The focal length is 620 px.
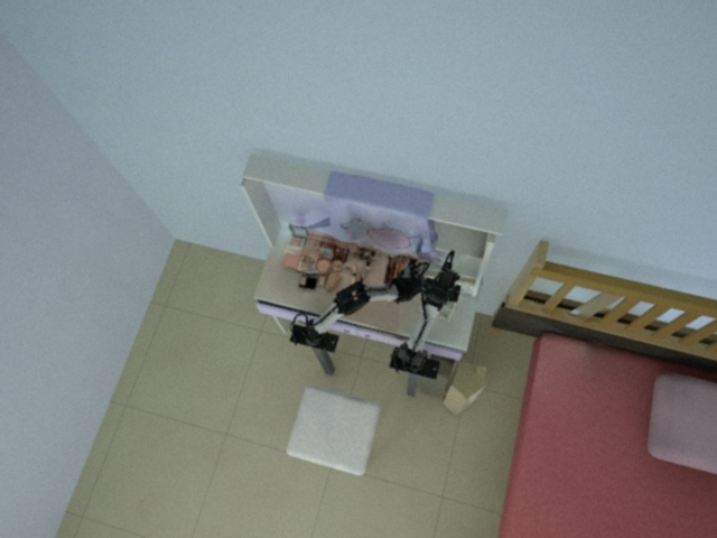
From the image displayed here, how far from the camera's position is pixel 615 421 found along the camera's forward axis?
2.888 metres

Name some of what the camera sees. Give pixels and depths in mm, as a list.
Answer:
- stool (324, 438): 2915 mm
- lavender curtain (364, 201): 2310 mm
- cardboard box (468, 381): 2861 mm

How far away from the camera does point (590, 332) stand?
2.941 metres

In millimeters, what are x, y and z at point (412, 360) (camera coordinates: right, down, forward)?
(204, 342, 2339)

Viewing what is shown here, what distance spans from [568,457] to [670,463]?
0.450 meters

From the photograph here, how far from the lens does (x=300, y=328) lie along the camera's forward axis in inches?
110.22

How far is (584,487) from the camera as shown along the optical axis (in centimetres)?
279.9

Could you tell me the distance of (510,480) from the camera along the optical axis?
2902mm

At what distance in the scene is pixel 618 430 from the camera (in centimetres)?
287.4

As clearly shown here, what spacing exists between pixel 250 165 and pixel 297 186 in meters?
0.209

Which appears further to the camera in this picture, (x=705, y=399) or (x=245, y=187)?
(x=705, y=399)

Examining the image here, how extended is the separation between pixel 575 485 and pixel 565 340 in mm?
670

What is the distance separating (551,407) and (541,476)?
1.045 ft

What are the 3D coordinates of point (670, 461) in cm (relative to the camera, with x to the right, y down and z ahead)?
(137.7, 84.8, 275.6)

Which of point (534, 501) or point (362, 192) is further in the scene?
point (534, 501)

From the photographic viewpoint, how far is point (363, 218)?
2612mm

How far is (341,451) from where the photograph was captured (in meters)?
2.892

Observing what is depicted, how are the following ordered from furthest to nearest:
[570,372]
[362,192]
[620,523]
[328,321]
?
[570,372] → [620,523] → [328,321] → [362,192]
